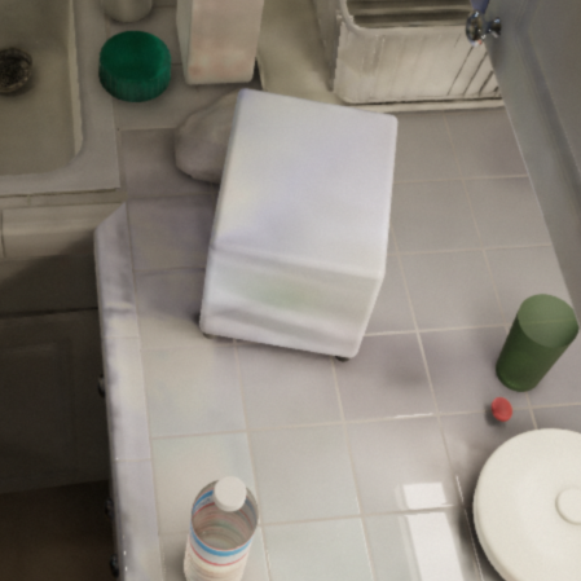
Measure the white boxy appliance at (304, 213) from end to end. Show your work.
Physical span ≈ 28.4 cm
Edges: (281, 346), (324, 102)
Apparent span = √((324 - 281)² + (346 - 102)²) = 248 px
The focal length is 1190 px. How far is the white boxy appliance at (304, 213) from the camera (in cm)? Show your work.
Depth = focal length × physical span / apparent span = 1190 × 28.4 / 248 = 136.3 cm
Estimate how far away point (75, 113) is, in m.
1.74
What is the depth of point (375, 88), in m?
1.60
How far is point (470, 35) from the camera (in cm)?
99.7
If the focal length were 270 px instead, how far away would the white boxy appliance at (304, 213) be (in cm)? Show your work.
Depth = focal length × physical span / apparent span = 270 × 28.4 / 248 = 30.9 cm
